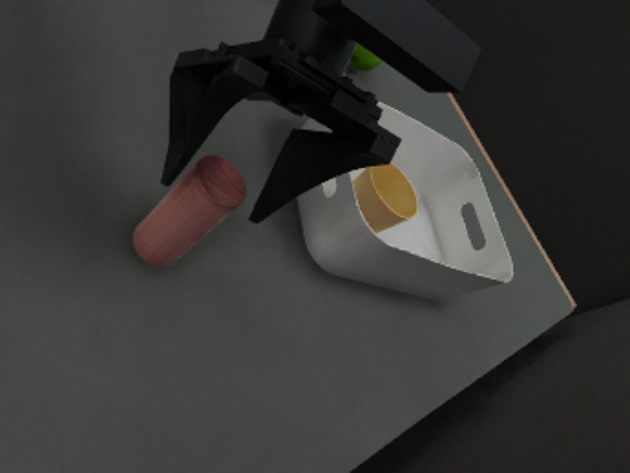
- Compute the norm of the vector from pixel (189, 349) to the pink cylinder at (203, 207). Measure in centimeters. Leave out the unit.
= 12.3
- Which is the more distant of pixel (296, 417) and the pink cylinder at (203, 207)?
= pixel (296, 417)
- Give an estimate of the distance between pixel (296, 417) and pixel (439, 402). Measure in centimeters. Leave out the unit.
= 22.0
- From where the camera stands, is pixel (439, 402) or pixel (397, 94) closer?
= pixel (439, 402)
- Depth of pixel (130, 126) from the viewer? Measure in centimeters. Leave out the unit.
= 50.7
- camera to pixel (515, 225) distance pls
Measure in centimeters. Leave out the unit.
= 103.9
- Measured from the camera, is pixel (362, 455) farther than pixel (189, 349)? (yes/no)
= Yes
